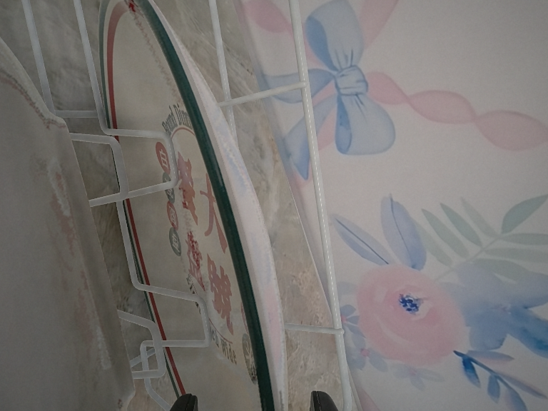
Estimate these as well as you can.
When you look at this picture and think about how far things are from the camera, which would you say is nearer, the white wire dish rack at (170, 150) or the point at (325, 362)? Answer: The white wire dish rack at (170, 150) is closer to the camera.
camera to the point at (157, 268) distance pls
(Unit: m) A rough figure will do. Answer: The depth is 0.22 m.
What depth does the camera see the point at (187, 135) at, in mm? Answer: It's roughly 141 mm from the lens.
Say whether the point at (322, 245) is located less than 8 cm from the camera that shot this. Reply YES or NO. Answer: NO
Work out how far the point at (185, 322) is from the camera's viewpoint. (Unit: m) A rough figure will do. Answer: The point at (185, 322) sits about 0.20 m away.
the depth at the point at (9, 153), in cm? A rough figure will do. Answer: 6 cm.
